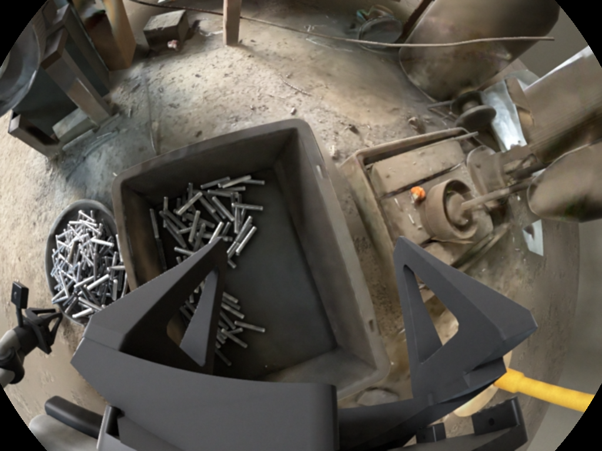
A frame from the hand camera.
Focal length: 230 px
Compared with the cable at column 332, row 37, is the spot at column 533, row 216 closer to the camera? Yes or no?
no

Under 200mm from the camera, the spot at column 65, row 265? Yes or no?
no

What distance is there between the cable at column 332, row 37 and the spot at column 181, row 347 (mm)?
Looks like 627mm.

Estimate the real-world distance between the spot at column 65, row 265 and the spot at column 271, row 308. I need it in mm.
444mm

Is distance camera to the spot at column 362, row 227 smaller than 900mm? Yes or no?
yes

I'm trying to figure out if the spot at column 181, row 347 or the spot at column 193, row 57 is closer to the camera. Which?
It's the spot at column 181, row 347.

